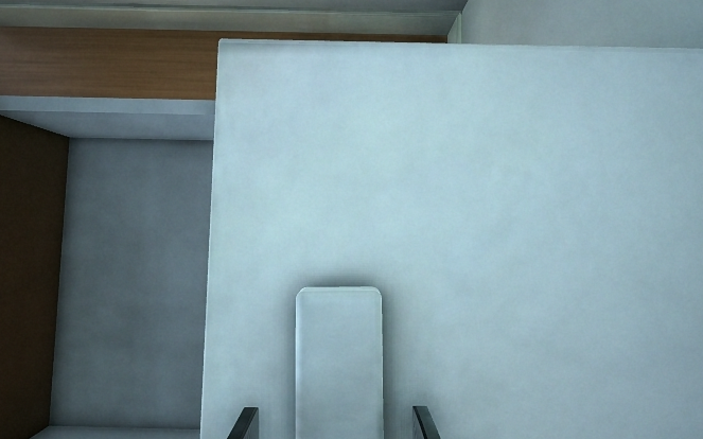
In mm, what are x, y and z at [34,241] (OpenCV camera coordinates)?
(-249, 17, 273)

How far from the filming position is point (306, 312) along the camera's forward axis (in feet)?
0.547

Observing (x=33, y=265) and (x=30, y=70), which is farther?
(x=30, y=70)

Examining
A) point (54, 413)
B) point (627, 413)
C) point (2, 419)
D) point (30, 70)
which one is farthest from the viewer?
point (30, 70)

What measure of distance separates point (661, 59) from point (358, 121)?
169 millimetres

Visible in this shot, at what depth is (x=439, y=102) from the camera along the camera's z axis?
18.7cm

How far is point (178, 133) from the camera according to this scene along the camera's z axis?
27.9 centimetres

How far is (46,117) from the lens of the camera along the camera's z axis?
0.244 meters

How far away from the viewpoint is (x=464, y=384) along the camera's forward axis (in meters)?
0.184

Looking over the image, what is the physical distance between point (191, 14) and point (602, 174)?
34.62 inches

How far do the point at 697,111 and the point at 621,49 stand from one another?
5.2cm

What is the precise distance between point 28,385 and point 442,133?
35.9 centimetres

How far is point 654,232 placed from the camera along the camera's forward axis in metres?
0.186

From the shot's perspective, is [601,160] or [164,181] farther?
[164,181]

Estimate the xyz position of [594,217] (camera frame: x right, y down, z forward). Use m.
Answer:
(0.129, -0.001, 0.186)

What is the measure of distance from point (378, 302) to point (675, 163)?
0.580 feet

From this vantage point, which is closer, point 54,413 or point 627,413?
point 627,413

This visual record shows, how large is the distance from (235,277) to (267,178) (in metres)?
0.055

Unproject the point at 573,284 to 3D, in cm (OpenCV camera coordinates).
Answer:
(11.6, 3.4, 18.5)

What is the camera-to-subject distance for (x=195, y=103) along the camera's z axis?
0.231 metres

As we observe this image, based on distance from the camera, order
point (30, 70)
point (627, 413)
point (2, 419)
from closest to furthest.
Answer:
point (627, 413)
point (2, 419)
point (30, 70)

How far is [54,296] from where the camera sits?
0.295 m

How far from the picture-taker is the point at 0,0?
2.454 feet
